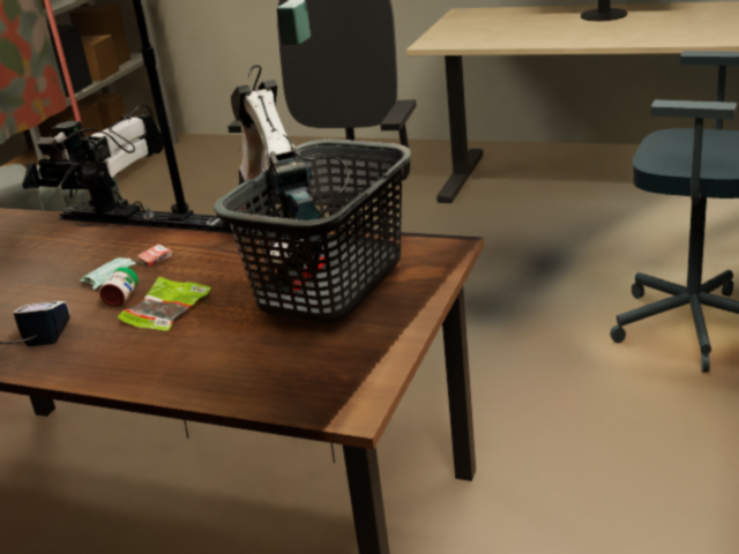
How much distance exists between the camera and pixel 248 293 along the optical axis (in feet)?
7.31

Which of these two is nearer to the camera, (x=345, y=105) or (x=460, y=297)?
(x=460, y=297)

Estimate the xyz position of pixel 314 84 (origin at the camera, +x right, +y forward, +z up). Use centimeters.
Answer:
(-21.3, 369.7, 74.7)

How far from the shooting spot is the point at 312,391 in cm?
184.6

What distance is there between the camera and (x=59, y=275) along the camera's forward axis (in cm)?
242.6

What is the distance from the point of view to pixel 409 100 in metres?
3.51

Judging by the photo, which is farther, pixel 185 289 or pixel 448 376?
pixel 448 376

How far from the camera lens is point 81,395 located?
6.323 feet

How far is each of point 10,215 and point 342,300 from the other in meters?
1.31

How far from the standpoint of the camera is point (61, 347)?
2099 mm

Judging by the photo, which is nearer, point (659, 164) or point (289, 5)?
point (289, 5)

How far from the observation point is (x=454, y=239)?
2363mm

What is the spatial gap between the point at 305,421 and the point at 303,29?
73.2 cm

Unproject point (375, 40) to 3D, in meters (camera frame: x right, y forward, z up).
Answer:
(0.024, 3.573, 0.887)

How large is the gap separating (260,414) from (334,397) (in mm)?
144

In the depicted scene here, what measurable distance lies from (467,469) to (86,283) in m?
1.15

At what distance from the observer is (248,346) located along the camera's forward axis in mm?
2018
